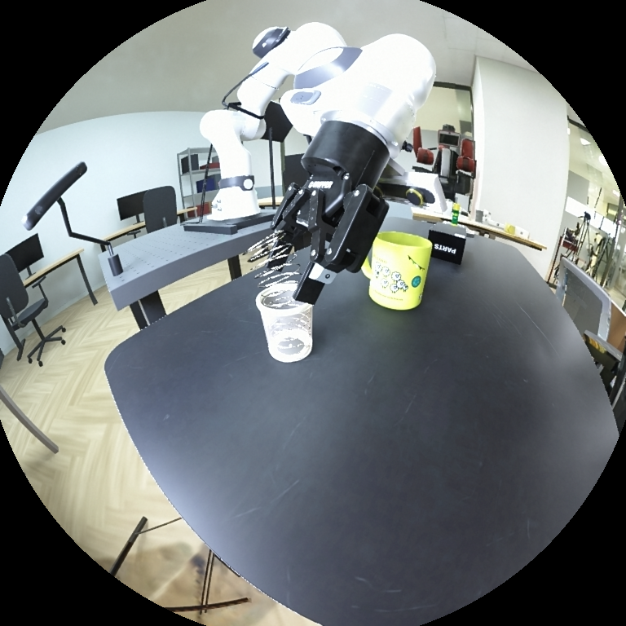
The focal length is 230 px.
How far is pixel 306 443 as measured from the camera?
0.157m

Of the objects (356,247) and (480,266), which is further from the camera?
(480,266)

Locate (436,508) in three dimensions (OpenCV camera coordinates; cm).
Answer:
(8.6, 13.6, 10.0)

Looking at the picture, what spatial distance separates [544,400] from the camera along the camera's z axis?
0.148 m

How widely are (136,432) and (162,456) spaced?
4.3 centimetres

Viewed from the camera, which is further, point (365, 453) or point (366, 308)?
point (366, 308)

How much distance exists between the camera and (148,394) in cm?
18.7

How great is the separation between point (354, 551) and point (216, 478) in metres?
0.110

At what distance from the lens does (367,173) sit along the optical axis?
163 mm

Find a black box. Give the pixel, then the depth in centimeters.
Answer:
(443, 246), 49.1 centimeters

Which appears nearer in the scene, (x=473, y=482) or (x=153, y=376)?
(x=473, y=482)

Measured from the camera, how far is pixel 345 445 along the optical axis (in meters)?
0.154

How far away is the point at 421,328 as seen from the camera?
0.275m

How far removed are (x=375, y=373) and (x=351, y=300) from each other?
0.148 metres

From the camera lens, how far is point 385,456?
0.143m

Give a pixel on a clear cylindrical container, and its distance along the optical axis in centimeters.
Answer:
(284, 315), 19.7 centimeters

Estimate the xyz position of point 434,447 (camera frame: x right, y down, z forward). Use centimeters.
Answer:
(9.7, 10.8, 14.3)

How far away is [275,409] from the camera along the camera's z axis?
18.5 centimetres

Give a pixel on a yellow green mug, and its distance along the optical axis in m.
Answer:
(395,288), 0.297 m

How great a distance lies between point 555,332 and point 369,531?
1.440 ft
